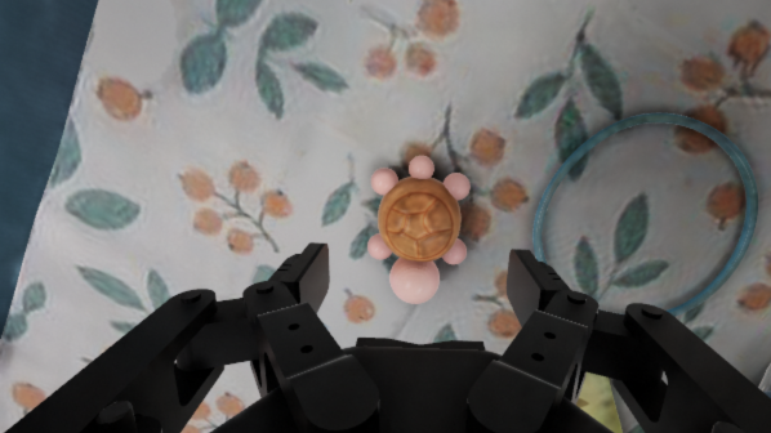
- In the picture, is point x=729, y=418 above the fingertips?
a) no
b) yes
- a)
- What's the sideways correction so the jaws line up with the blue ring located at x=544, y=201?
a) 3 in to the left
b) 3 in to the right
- b)
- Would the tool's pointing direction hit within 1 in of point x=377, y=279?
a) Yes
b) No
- b)
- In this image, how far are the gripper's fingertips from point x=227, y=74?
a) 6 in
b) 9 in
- a)
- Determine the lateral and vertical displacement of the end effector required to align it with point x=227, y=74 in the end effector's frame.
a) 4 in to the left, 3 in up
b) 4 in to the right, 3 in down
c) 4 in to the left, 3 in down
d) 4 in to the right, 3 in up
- a)
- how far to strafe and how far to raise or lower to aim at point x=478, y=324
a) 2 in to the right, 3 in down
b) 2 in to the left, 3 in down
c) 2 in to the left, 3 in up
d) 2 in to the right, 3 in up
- a)
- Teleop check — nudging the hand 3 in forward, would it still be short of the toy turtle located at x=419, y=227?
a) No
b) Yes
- a)
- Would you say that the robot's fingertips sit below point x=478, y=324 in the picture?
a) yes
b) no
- b)
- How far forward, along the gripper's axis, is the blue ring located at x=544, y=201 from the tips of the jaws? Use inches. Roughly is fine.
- 3 in.
